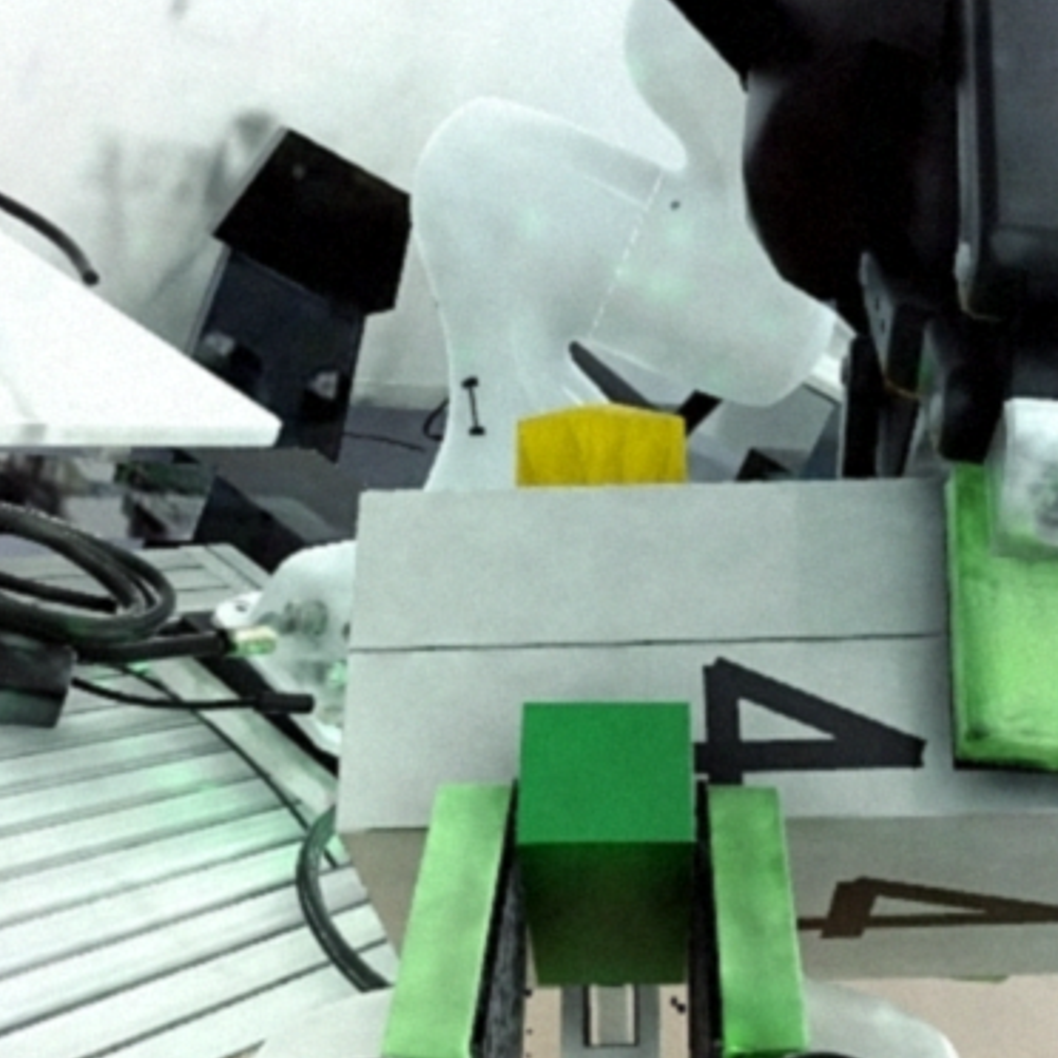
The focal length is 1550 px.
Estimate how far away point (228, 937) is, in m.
0.790
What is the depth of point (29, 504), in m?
1.548
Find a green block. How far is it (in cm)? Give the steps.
Pixel: (607, 817)
Edges: (521, 871), (693, 871)
Apparent size = 693 - 521 = 172 px
Actual size: about 1.6 cm
Depth = focal length * actual size / apparent size = 1550 * 1.6 / 172 = 14.4 cm
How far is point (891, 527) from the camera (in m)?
0.188
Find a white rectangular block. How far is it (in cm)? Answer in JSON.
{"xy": [883, 553], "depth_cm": 18.6}
